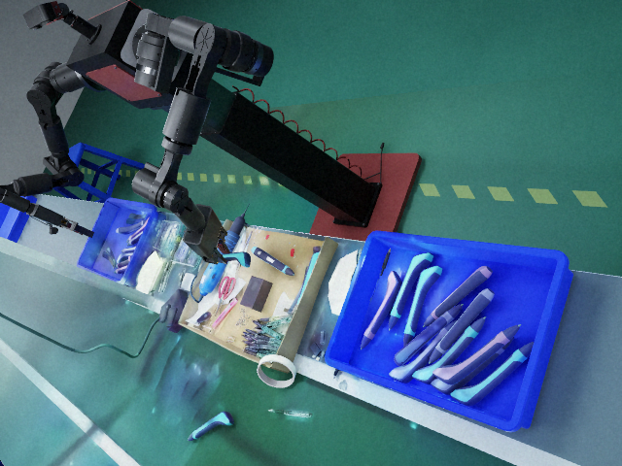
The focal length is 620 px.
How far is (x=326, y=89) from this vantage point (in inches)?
122.97

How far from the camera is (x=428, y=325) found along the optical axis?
3.928 feet

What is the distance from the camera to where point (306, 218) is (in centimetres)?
281.6

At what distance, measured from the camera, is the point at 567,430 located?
37.58 inches

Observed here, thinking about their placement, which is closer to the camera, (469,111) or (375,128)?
(469,111)

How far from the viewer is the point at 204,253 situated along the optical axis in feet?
4.762

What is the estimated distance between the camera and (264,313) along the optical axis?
1.579 meters

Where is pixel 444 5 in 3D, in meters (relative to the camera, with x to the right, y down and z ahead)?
(0.586, -0.999, 2.732)

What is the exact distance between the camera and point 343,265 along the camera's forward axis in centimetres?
144.1

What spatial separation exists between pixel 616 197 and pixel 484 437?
1082 millimetres

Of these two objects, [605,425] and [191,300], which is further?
[191,300]

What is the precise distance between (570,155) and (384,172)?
29.45 inches

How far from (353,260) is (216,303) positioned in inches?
19.74

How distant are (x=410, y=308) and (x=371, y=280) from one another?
13.1cm

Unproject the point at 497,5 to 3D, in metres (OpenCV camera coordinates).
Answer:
(0.746, -0.914, 2.499)

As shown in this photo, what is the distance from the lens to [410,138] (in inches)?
100.18

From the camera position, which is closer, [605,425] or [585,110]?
[605,425]

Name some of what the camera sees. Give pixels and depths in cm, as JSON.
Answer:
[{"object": "purple pen", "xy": [478, 307], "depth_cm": 111.7}, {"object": "brown cardboard tray", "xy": [292, 341], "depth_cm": 142.8}, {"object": "red handled scissors", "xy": [228, 282], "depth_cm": 172.1}, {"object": "light blue pen", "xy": [427, 279], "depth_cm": 122.8}]
